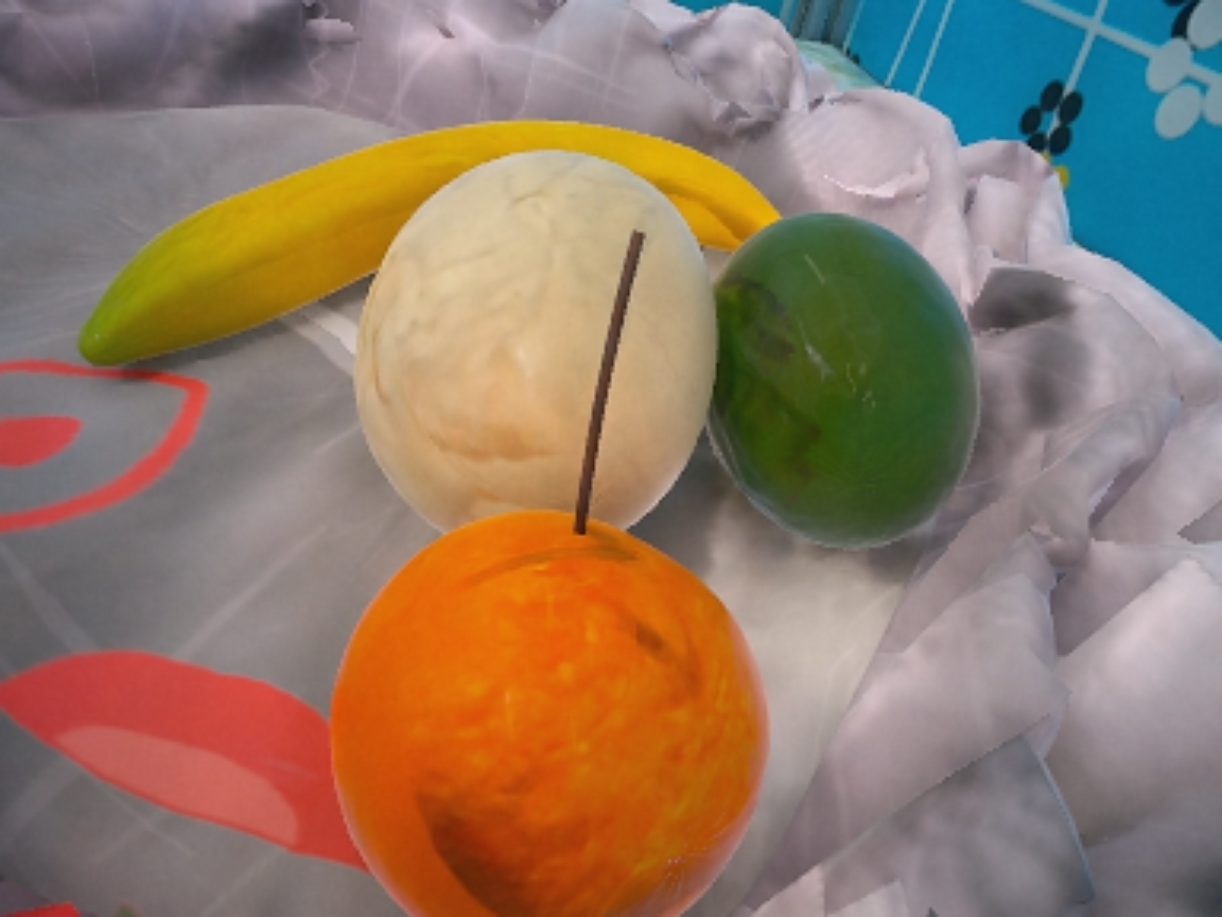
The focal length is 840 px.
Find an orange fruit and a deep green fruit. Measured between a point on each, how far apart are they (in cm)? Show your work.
Orange fruit: pixel (485, 673), depth ≈ 8.3 cm
Deep green fruit: pixel (819, 367), depth ≈ 13.7 cm
Offset across the image ≈ 5.7 cm
Depth offset = 13.7 - 8.3 = 5.4 cm
Total distance = sqrt(offset across the image^2 + depth offset^2) = sqrt(5.7^2 + 5.4^2) = 7.9 cm
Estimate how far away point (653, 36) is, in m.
0.273
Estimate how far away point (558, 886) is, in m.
0.082
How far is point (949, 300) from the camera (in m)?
0.152
